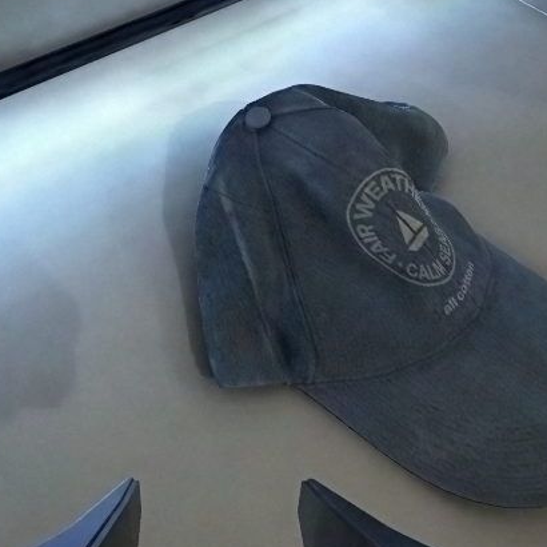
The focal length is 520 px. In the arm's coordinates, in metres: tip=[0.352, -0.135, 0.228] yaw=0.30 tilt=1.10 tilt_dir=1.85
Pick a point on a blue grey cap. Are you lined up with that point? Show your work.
Blue grey cap: pixel (339, 239)
Where the gripper would land if lowered vertically: (195, 543)
Error right in the image ≈ 0.069 m
Error up in the image ≈ 0.126 m
Image right, in the arm's axes = (cos(yaw), sin(yaw)) = (cos(0.30), sin(0.30)) = (0.955, 0.296)
Image up, in the arm's axes = (-sin(yaw), cos(yaw)) = (-0.296, 0.955)
Move = error right × image right + error up × image up = 0.069 × (0.955, 0.296) + 0.126 × (-0.296, 0.955) = (0.029, 0.141) m
New position = tip + move = (0.352, -0.135) + (0.029, 0.141) = (0.381, 0.006) m
Length of the move = √(0.029² + 0.141²) = 0.144 m
Lined up (within 0.02 m)? 0.144 ≥ 0.02, so no
